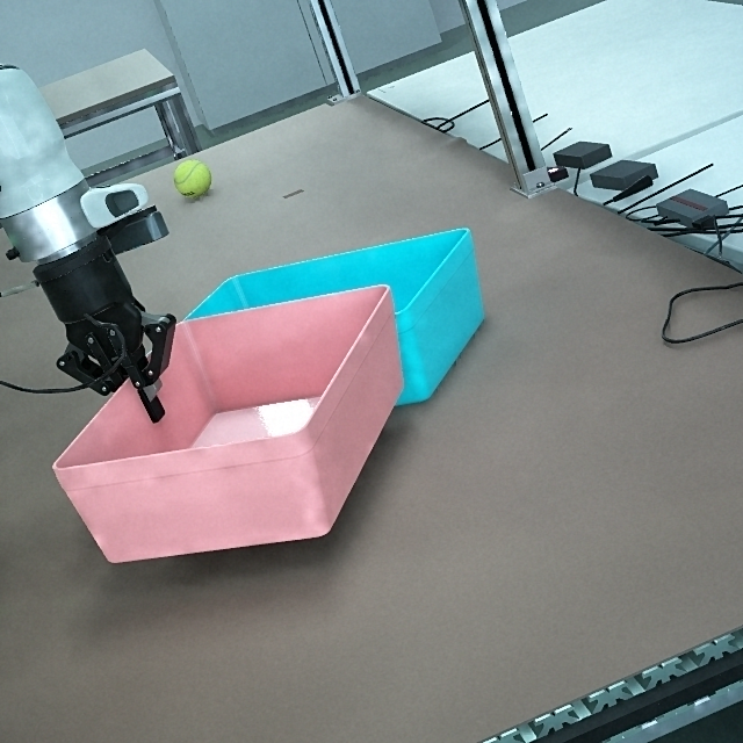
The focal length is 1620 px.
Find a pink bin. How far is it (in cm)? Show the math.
Location: (243, 435)
Edges: (53, 464), (395, 402)
Size in the image = sqrt((395 - 53)^2 + (464 - 402)^2) = 348 px
Physical size: about 33.1 cm
Distance = focal length * physical size / size in the image = 1620 * 33.1 / 348 = 154.1 cm
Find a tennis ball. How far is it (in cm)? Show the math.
Location: (185, 174)
Edges: (174, 178), (211, 178)
Size in the image = 211 - 174 = 37 px
Physical size: about 6.6 cm
Distance = focal length * physical size / size in the image = 1620 * 6.6 / 37 = 289.0 cm
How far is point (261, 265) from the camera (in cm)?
236.1
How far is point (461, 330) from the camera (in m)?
1.757
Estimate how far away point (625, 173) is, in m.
2.136
